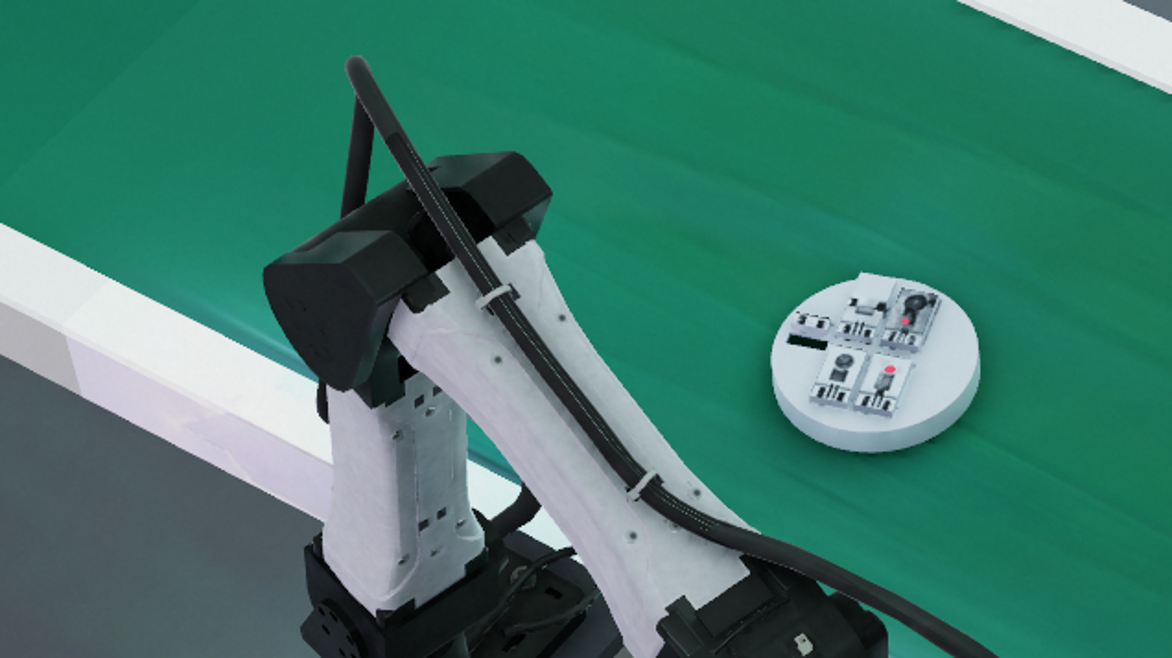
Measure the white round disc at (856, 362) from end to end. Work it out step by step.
Actual size ≈ 10.6 cm
Opposite edges: (772, 362), (980, 362)
Apparent size = 980 - 772 = 208 px
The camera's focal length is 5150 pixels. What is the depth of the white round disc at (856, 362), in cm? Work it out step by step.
Distance from the camera = focal length × actual size / apparent size = 5150 × 10.6 / 208 = 262.5 cm
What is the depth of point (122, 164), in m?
2.763
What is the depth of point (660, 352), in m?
2.647
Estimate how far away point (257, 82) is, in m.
2.793
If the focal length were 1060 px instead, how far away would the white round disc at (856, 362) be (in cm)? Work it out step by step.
Distance from the camera = focal length × actual size / apparent size = 1060 × 10.6 / 208 = 54.0 cm
